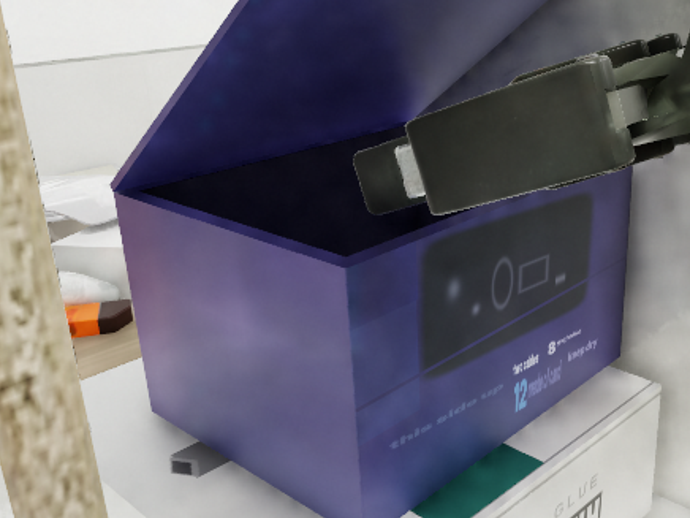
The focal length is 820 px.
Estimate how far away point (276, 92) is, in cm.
31.7
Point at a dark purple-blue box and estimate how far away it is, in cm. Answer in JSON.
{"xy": [500, 300], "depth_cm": 31.5}
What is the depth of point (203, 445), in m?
0.343
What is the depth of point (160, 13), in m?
1.271
